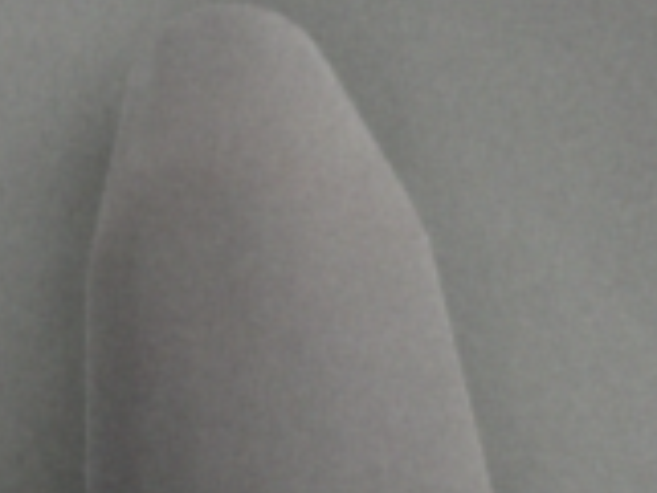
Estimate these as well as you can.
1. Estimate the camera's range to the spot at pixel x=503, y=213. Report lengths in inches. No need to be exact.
7 inches
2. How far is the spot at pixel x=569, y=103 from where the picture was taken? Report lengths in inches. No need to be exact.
7 inches
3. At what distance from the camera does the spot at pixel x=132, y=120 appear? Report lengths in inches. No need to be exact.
6 inches
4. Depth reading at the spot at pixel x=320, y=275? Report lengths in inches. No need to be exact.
5 inches
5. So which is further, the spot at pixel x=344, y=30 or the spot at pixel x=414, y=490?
the spot at pixel x=344, y=30
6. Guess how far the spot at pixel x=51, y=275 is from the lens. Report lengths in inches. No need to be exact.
7 inches
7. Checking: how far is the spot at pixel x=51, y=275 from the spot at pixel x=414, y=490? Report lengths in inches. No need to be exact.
3 inches
